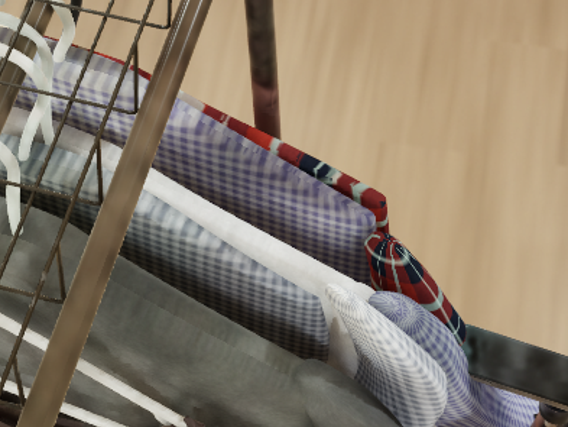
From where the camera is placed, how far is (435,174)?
2460 millimetres

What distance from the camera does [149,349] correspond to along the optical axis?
0.861 m

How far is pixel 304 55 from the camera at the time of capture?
101.70 inches

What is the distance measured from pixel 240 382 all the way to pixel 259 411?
35 mm

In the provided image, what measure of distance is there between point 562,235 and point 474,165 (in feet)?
0.639

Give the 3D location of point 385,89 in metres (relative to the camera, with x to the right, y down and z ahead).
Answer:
(0.180, -0.221, 2.546)

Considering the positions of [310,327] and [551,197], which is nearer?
[310,327]

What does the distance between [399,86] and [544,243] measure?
0.392m

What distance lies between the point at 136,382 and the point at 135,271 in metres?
0.098

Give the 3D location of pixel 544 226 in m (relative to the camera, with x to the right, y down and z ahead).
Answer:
(0.437, 0.022, 2.408)

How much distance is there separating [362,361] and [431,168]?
154.5 centimetres

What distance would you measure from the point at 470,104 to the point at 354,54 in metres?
0.229

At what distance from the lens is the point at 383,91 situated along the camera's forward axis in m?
2.543

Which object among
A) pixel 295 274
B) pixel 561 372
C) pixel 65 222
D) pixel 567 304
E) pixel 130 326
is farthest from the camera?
pixel 567 304

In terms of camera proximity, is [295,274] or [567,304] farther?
[567,304]

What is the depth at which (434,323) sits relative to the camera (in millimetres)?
924

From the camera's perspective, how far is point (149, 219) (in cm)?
89.8

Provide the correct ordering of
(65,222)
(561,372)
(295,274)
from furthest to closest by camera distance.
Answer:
(561,372) → (295,274) → (65,222)

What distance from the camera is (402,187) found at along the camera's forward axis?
2.449m

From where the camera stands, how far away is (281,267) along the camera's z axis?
905 millimetres

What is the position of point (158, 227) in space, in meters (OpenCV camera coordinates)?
(-0.079, 0.009, 0.901)

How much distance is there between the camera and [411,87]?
2.547 m

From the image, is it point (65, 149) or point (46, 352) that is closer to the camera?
point (46, 352)
